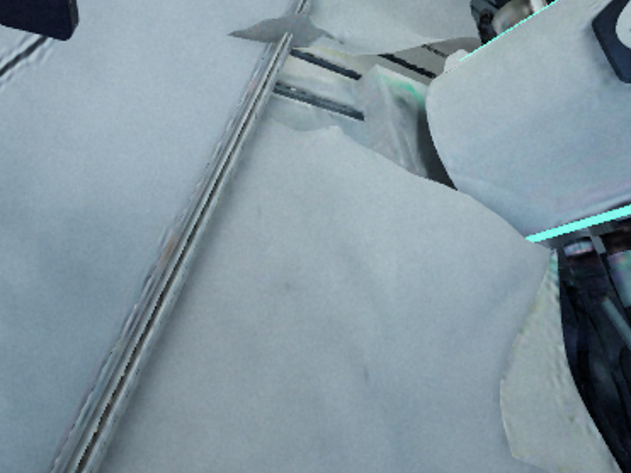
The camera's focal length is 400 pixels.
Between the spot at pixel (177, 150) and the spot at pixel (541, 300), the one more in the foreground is the spot at pixel (177, 150).
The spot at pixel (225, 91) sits 0.221 meters from the camera.
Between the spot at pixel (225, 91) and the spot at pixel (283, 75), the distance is 0.076 meters.
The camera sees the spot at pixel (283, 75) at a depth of 0.286 meters.
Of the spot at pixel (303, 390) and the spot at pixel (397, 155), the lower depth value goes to the spot at pixel (303, 390).
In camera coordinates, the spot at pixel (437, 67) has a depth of 0.463 meters.
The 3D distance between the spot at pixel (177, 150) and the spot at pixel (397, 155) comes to 0.172 meters.
